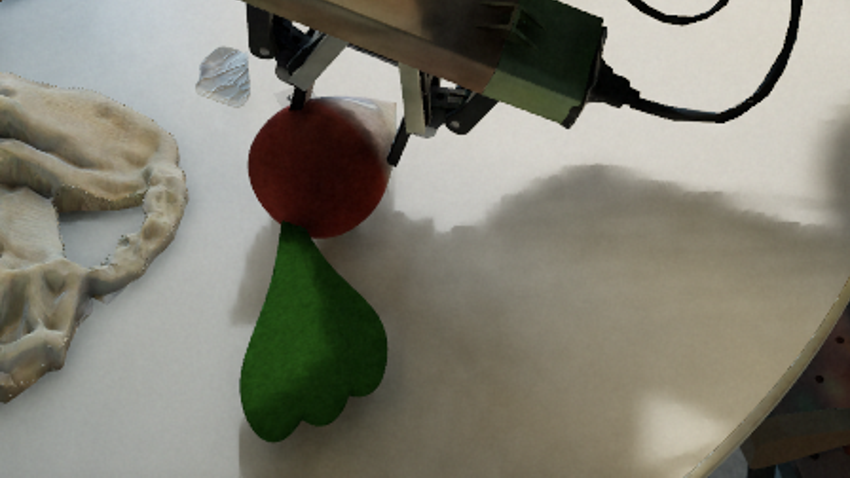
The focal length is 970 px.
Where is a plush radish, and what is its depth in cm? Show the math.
Location: (336, 165)
Edges: (310, 424), (323, 96)
Apparent span = √((323 − 310)² + (424 − 96)²) = 328 px
Real span ≈ 16.8 cm
Distance from the camera = focal length × real span ÷ apparent span = 970 × 16.8 ÷ 328 = 49.7 cm
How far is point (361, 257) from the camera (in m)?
0.536
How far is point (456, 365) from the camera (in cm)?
47.6
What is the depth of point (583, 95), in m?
0.346
